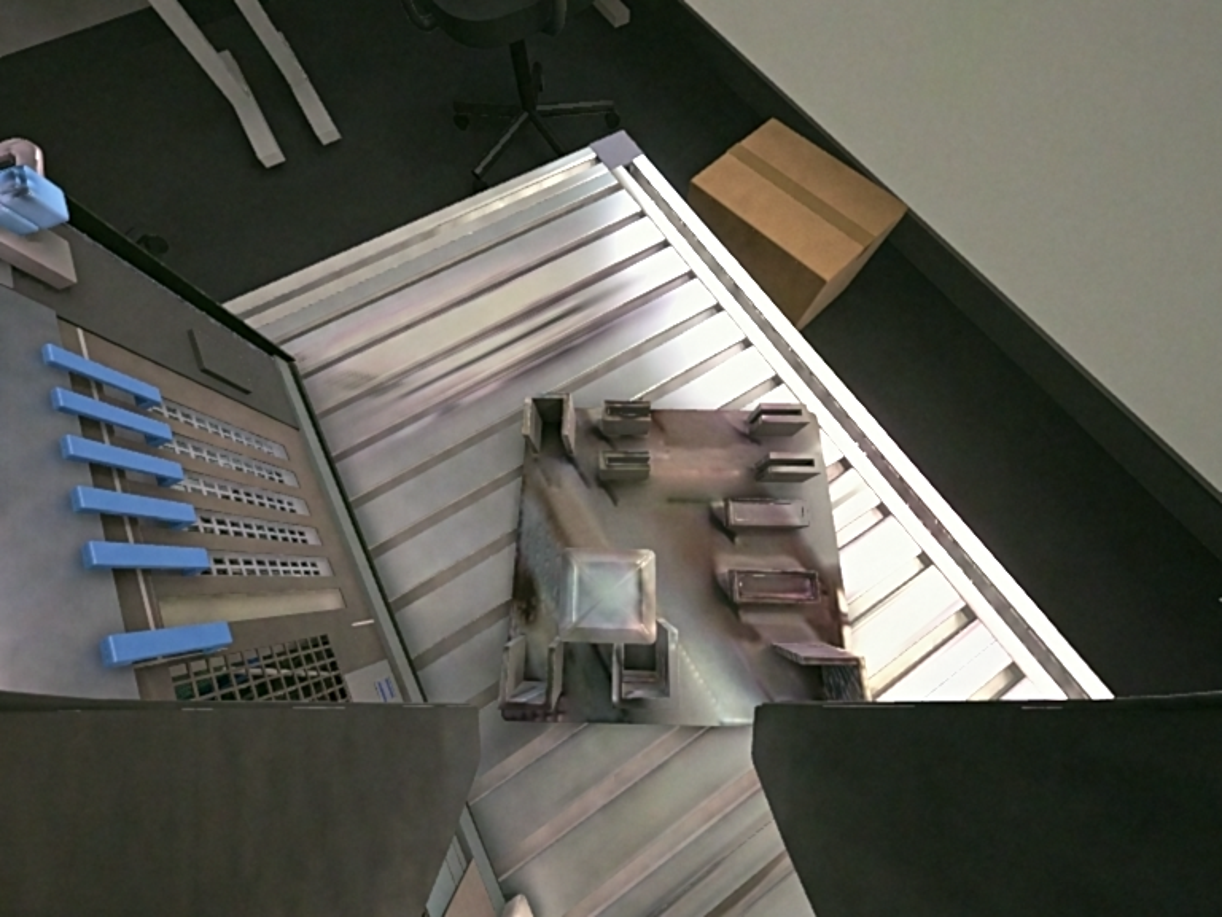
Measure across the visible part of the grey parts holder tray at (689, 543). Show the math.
Real size: about 21.9 cm
Opposite edges: (515, 556), (839, 563)
Size in the image = sqrt((839 - 515)^2 + (563 - 556)^2) = 324 px
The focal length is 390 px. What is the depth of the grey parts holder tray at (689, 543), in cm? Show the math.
Distance = focal length * real size / size in the image = 390 * 21.9 / 324 = 26.4 cm
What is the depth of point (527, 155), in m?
1.487
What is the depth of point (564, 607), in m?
0.120
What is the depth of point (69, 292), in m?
0.163
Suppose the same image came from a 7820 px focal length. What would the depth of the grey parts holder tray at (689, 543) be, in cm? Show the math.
Distance = focal length * real size / size in the image = 7820 * 21.9 / 324 = 528.6 cm
